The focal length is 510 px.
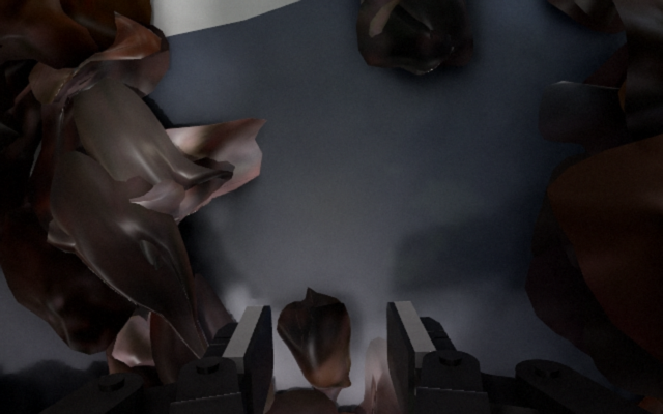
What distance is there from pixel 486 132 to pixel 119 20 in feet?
0.46

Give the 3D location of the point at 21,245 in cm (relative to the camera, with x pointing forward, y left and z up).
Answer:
(17.5, 10.6, -1.3)

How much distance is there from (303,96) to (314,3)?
0.114ft

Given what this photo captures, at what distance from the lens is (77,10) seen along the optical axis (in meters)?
0.18

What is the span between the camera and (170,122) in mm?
191

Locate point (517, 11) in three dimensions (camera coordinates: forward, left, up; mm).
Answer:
(190, -69, 73)

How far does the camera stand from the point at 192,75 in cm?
19.1

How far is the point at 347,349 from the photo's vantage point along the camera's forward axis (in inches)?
7.58

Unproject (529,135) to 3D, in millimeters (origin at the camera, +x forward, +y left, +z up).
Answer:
(191, -74, 27)

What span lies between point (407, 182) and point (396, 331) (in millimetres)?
71

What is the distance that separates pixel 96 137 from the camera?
18.0 centimetres

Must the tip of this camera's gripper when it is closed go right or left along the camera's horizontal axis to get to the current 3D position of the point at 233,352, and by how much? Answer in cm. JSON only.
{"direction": "left", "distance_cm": 2.2}

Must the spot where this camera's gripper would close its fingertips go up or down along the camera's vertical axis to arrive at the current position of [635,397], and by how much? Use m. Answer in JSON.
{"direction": "down", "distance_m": 0.033}

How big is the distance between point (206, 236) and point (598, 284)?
137 millimetres

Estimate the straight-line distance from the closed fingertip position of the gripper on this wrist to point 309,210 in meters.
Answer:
0.06

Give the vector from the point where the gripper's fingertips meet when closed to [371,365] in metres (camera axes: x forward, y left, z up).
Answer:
(0.043, -0.016, -0.020)

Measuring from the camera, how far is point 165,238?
18.1 centimetres

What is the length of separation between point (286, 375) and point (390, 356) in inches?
2.29

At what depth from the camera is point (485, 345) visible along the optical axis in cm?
19.3

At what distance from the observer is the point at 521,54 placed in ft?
0.63

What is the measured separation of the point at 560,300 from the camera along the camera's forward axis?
156 mm

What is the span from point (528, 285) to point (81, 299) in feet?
0.49
